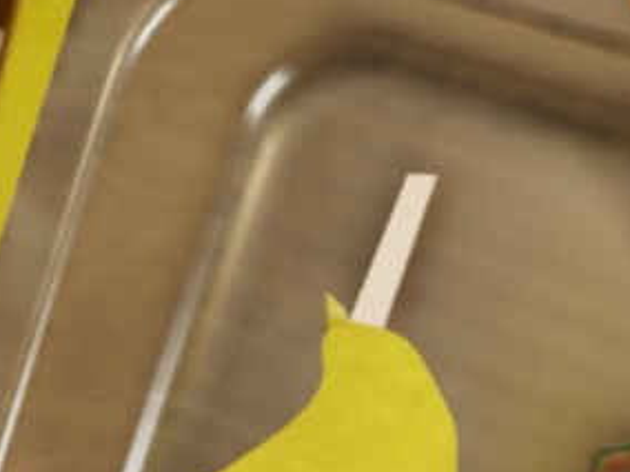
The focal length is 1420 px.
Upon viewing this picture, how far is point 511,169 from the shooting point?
0.326 meters

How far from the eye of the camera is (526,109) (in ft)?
1.065

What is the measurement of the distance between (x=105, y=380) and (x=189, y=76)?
0.238ft

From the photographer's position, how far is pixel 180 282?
341mm

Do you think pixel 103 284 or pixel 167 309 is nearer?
pixel 103 284

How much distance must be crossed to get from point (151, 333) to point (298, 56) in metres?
0.074

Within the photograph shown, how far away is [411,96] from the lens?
334mm

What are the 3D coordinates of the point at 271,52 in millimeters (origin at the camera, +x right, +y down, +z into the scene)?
(-10, -43, 330)

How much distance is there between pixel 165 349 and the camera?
34.4cm

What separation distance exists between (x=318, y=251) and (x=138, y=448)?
0.066m

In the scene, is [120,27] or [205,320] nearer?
[120,27]

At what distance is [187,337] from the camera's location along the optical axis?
34.7 centimetres

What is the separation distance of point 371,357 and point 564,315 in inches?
5.27

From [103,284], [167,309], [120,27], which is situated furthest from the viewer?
[167,309]

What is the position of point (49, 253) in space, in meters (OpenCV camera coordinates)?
(-0.055, 0.004, 0.294)

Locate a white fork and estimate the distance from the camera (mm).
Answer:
[376,313], 329 mm

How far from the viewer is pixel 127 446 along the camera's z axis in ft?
1.132

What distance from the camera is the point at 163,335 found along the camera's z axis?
13.48 inches
